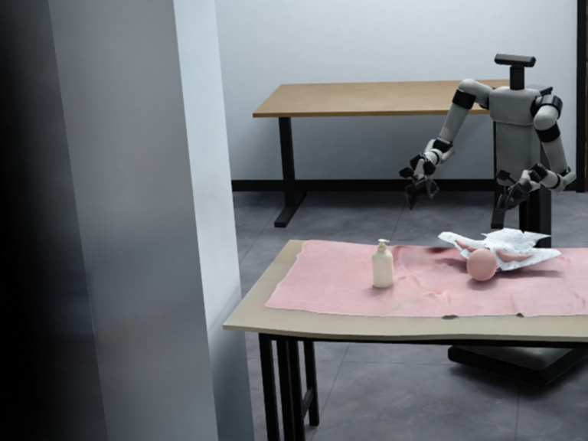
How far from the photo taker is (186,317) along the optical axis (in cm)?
455.6

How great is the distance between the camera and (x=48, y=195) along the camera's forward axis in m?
4.523

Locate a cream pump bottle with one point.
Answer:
[379,257]

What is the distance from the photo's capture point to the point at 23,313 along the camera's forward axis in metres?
4.721

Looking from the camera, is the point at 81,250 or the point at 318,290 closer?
the point at 318,290

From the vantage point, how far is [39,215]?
4.560 m

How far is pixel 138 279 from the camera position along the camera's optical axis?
4552mm

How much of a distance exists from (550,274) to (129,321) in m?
1.605

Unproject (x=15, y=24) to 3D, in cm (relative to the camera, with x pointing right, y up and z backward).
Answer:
(-100.6, 70.7, -432.0)

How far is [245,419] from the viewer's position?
452.9cm

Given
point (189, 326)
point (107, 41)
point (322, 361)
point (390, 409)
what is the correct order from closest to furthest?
point (107, 41) < point (189, 326) < point (390, 409) < point (322, 361)

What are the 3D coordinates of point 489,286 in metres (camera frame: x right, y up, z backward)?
(0.693, -0.235, -4.235)

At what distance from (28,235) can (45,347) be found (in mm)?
476

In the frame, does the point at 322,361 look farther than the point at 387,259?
Yes

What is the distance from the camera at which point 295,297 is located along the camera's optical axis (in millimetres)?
4241

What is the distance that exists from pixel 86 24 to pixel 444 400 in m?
2.141

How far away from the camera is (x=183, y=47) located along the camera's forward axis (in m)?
3.779

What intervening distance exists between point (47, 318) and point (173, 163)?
0.871 metres

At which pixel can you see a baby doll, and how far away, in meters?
(495, 244), 4.363 meters
